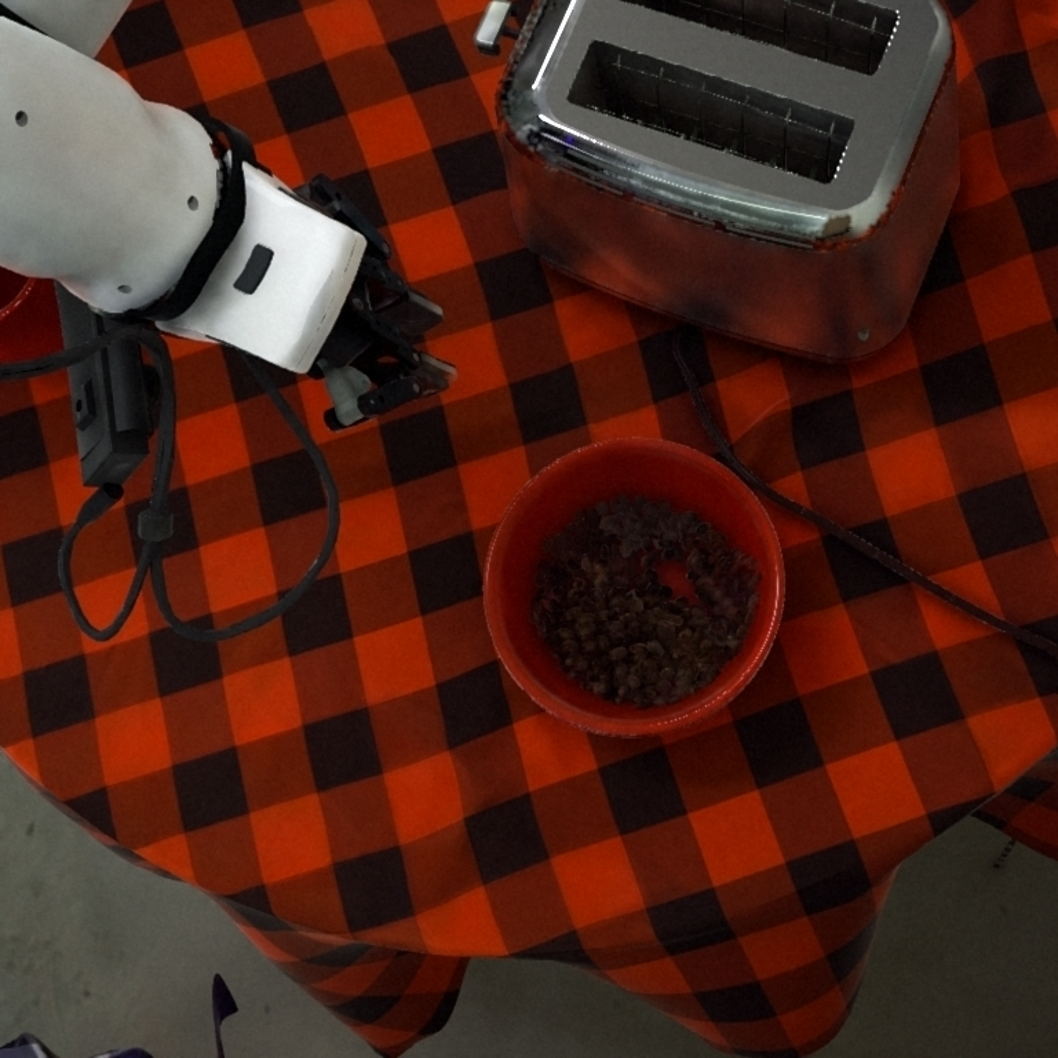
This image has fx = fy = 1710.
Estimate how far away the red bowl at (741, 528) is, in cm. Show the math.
True size ~ 16.0 cm
Edges: (483, 586), (784, 586)
Size in the image = 784 - 483 = 301 px
Distance from the camera = focal length * true size / size in the image = 1710 * 16.0 / 301 = 90.9 cm
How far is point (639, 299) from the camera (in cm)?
98.3
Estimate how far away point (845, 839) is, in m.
0.93
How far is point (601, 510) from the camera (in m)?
0.96
